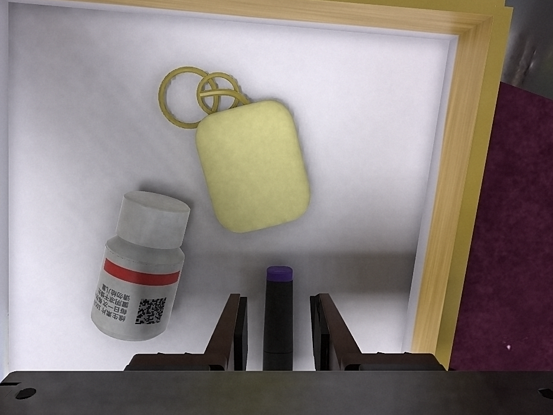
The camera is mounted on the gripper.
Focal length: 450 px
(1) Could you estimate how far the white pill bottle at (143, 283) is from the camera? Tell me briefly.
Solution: The depth of the white pill bottle at (143, 283) is 19.6 centimetres.
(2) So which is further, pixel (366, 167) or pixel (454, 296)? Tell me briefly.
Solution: Out of pixel (366, 167) and pixel (454, 296), the one further from the camera is pixel (366, 167).
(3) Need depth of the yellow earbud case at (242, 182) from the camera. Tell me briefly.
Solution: The yellow earbud case at (242, 182) appears at a camera distance of 20.0 centimetres.
